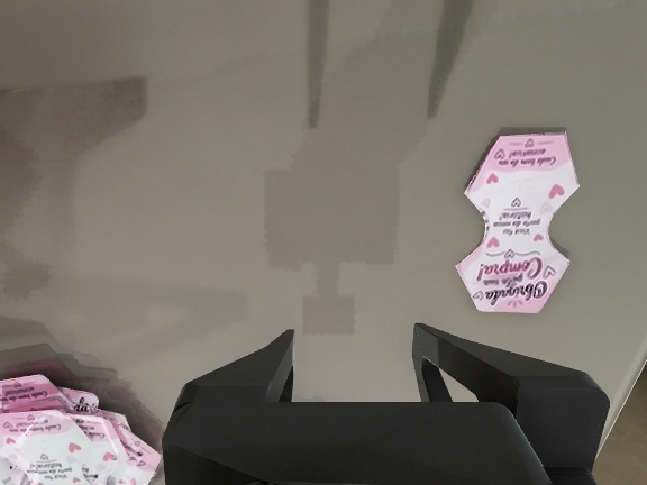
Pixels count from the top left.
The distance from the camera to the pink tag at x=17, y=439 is 22.5 cm.
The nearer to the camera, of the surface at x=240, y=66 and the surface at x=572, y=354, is the surface at x=240, y=66.
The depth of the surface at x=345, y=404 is 9.3 cm.
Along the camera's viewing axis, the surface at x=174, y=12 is 17.5 cm out.
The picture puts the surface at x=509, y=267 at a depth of 21.4 cm.
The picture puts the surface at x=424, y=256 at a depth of 21.2 cm.
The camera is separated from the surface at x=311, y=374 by 23.2 cm.
